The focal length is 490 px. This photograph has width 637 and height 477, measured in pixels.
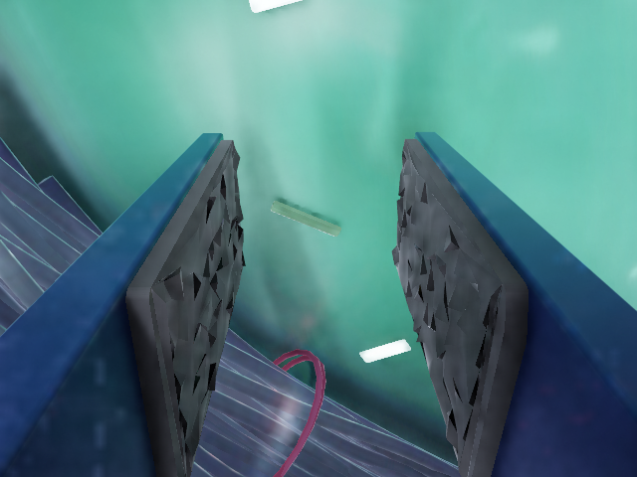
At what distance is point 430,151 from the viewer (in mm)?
76

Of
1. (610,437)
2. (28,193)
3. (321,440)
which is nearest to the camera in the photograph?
(610,437)

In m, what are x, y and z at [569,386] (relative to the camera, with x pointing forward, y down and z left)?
(0.035, 0.010, -0.018)

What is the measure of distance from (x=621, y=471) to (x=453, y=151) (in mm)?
54

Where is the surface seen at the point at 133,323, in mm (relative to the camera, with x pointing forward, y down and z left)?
(42, 7, 16)

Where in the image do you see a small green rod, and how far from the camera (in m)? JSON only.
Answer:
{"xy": [305, 221], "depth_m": 0.119}

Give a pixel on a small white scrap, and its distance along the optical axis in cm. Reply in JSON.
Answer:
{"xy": [390, 351], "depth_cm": 13.8}

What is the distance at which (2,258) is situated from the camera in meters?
0.086

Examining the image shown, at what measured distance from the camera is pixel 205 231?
6.1 cm

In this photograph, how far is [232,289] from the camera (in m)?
0.081

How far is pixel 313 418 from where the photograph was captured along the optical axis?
10.8 cm

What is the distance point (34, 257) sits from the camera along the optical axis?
0.312 feet

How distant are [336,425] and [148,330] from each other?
96 mm

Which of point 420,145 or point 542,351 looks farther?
point 420,145

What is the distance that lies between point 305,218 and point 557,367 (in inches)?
3.40

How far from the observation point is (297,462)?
0.398 feet

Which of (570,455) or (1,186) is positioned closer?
(570,455)

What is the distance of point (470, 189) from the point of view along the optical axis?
0.198 feet

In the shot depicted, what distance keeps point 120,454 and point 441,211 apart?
0.043m
